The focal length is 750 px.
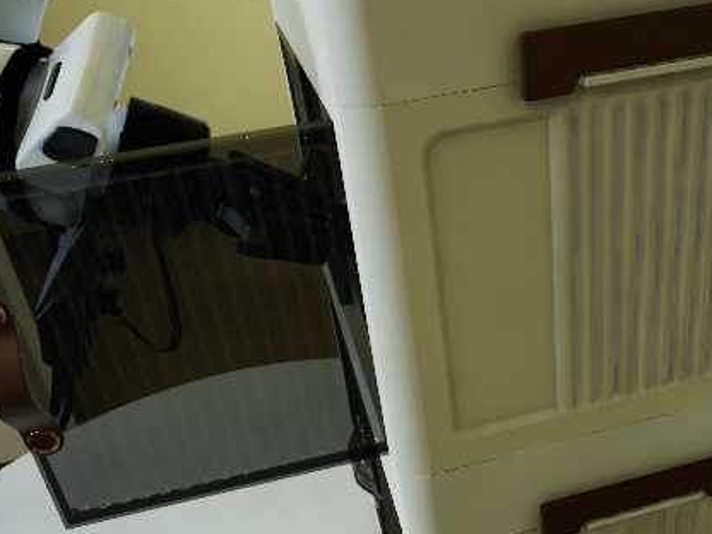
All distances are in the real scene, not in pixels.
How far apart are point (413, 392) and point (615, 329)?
0.113m

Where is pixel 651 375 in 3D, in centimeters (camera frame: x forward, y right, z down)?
(40.2, 16.5, 6.1)

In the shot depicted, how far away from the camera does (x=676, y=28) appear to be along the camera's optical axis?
0.313 metres

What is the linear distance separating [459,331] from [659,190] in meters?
0.120

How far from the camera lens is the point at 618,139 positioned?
13.36 inches

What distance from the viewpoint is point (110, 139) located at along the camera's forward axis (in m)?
0.418

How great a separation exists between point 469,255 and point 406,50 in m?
0.101

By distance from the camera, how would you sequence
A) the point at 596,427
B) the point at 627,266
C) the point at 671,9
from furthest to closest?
the point at 596,427 > the point at 627,266 > the point at 671,9

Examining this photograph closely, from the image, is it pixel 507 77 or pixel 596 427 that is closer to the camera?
pixel 507 77

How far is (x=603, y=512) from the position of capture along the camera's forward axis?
1.405ft

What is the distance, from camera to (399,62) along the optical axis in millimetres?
307

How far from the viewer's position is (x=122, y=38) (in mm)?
379

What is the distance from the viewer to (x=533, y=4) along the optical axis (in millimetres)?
305

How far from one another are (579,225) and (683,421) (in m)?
0.152

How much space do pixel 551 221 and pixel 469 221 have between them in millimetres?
42

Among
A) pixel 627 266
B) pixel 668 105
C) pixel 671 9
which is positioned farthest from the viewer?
pixel 627 266

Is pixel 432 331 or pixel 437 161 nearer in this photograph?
pixel 437 161

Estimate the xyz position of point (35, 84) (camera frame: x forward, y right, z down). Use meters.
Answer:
(0.397, -0.161, -0.092)

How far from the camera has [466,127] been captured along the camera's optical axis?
323 mm

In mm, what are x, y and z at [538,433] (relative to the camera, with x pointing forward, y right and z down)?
(402, 101, 92)

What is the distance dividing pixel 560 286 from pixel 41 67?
289 millimetres

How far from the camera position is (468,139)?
0.329 metres
